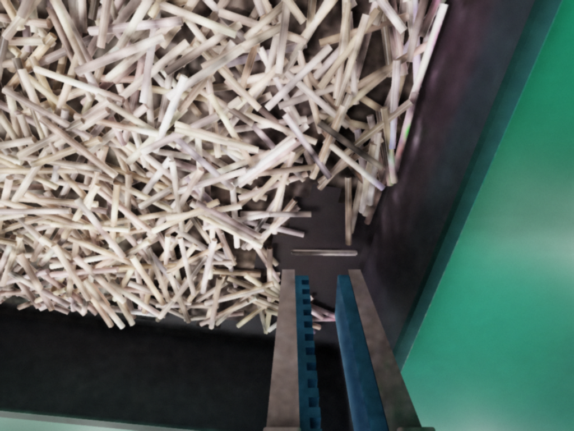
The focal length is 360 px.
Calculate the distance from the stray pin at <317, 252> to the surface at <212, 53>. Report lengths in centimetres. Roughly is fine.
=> Looks like 8 cm.
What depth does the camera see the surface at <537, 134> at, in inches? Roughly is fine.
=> Around 5 in.
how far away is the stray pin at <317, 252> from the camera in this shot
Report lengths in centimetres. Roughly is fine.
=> 14 cm, roughly.
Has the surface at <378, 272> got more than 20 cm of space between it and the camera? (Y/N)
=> N
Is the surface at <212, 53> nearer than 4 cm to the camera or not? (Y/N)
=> N
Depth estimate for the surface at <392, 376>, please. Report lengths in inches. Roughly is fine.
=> Looks like 3 in.
